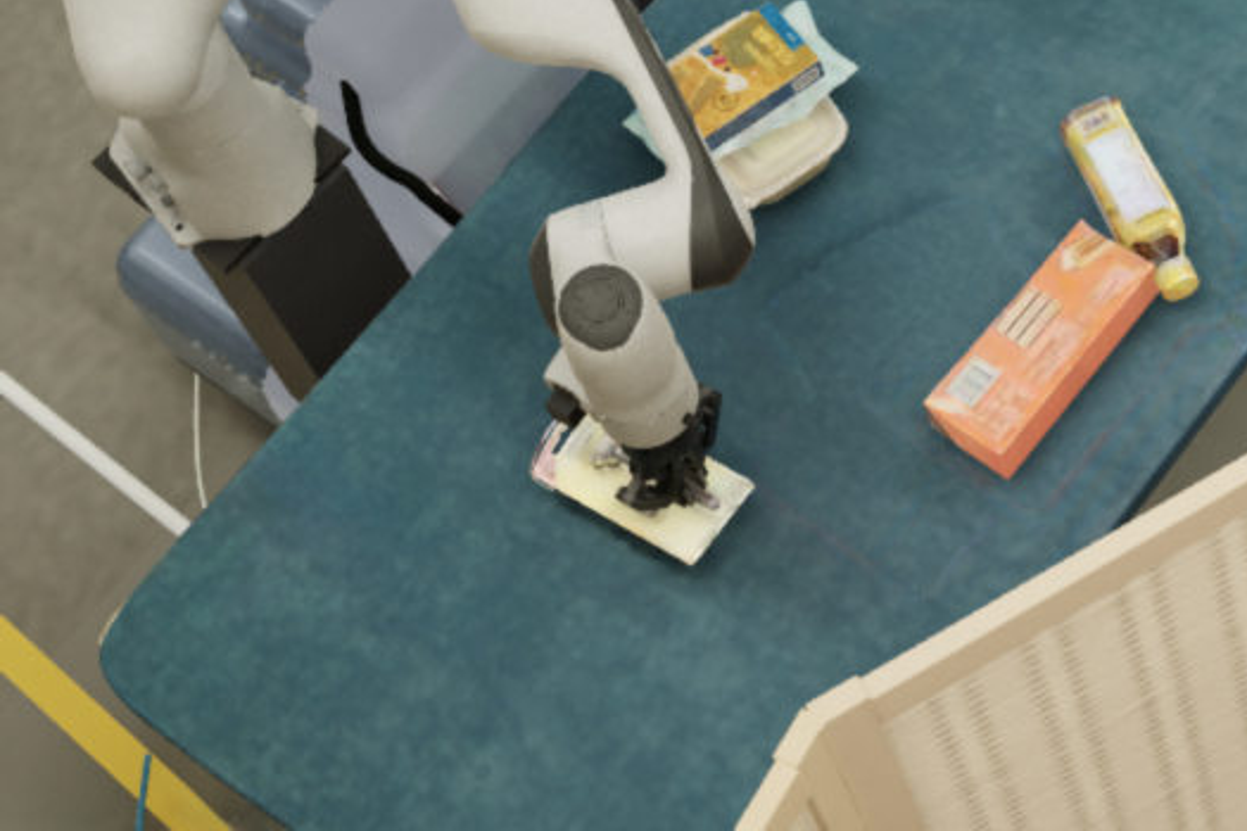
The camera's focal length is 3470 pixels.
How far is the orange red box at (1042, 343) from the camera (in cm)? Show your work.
Actual size: about 23.2 cm
Edges: (961, 446), (1121, 246)
Size in pixels = sqrt((1121 - 961)^2 + (446 - 246)^2) = 256 px
Distance from the camera = focal length * actual size / size in pixels = 3470 * 23.2 / 256 = 314.5 cm
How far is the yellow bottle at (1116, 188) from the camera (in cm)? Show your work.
Actual size: about 6.2 cm
Edges: (1095, 200), (1155, 168)
Size in pixels = sqrt((1155 - 1095)^2 + (200 - 168)^2) = 68 px
Distance from the camera = focal length * actual size / size in pixels = 3470 * 6.2 / 68 = 316.4 cm
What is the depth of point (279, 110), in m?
3.313
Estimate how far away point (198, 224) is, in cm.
332.2
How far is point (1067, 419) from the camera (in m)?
3.101
